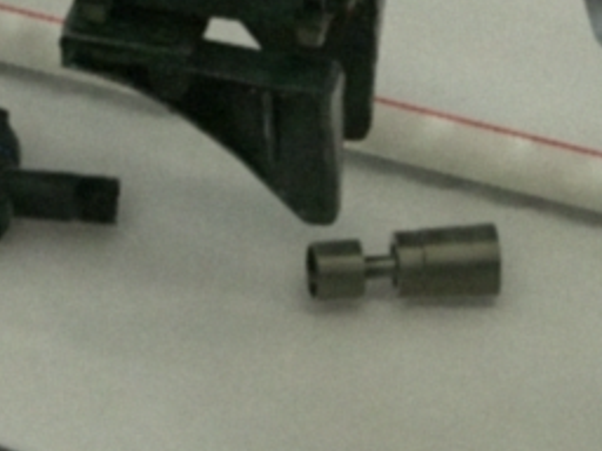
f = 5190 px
Let me know whether the dark cylindrical faucet fitting at pixel (440, 268) is farther from the camera than 13 ft. Answer: No.
I'd like the distance from the camera to pixel (499, 153). In feet, please. Answer: 6.7 ft.
Need depth of pixel (278, 146) from the camera. In feet, please. Answer: 6.3 ft.
Say the depth of pixel (151, 238). In feet, please. Answer: 6.7 ft.
